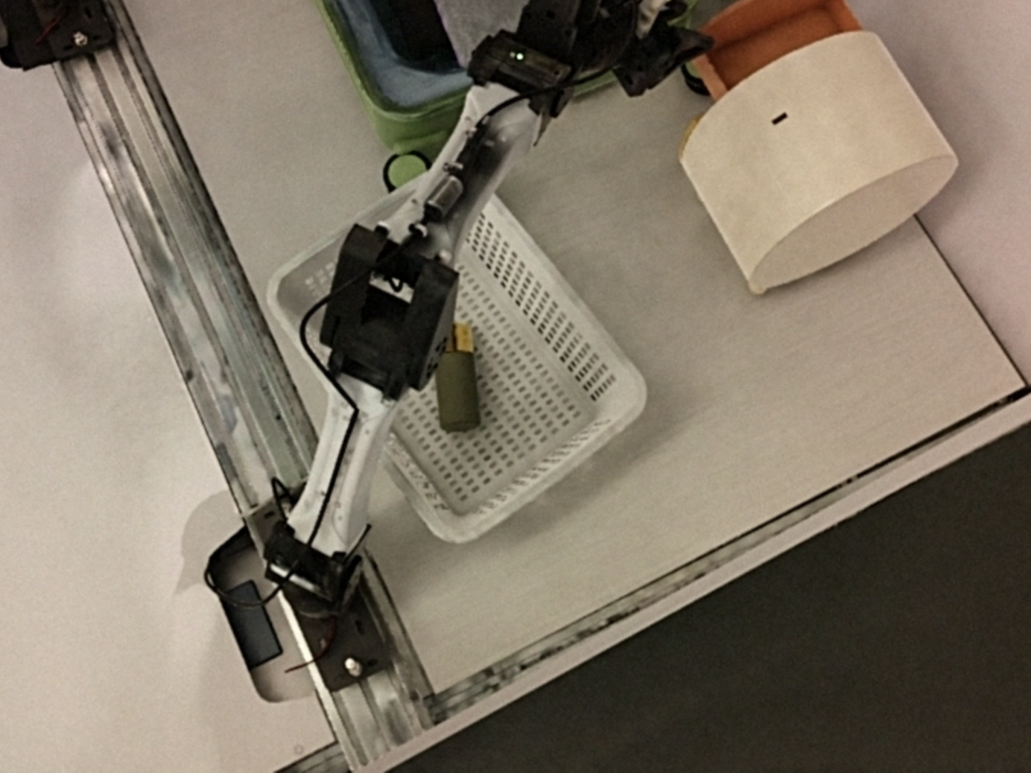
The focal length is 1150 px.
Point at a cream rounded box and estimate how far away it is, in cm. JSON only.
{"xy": [829, 148], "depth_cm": 110.2}
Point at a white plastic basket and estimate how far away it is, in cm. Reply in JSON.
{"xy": [634, 393], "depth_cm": 117.1}
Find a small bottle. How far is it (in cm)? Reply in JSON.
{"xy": [449, 394], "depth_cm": 122.5}
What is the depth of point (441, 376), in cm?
123.6
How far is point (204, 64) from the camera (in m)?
1.394
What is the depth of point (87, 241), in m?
1.299
